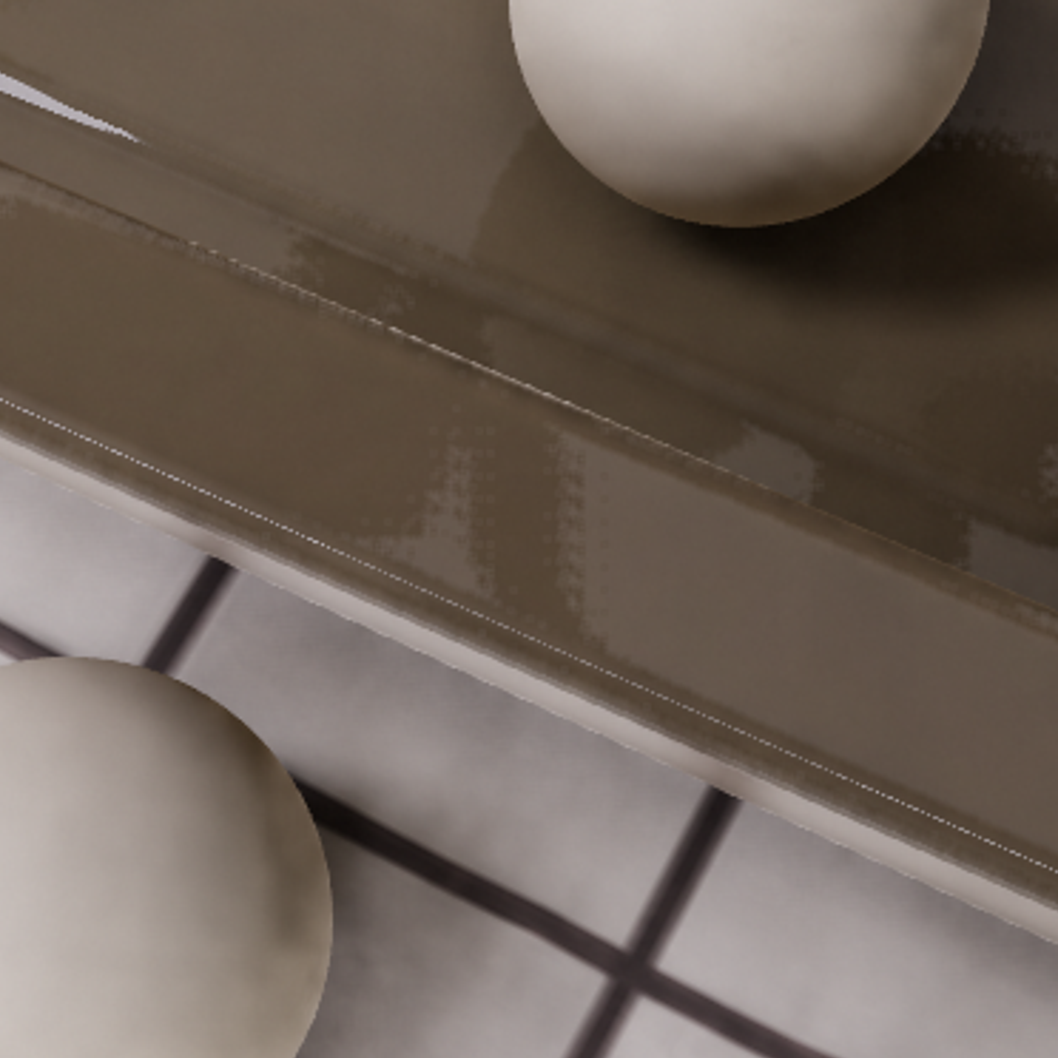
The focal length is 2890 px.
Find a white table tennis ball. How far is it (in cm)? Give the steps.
Position in the image: (794, 4)
Opposite edges: (512, 22), (986, 22)
Span in pixels = 986 - 512 = 474 px
Physical span: about 3.8 cm
Depth = focal length * physical span / span in pixels = 2890 * 3.8 / 474 = 23.2 cm
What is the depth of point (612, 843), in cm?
24.2
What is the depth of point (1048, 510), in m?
0.249
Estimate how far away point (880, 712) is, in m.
0.149
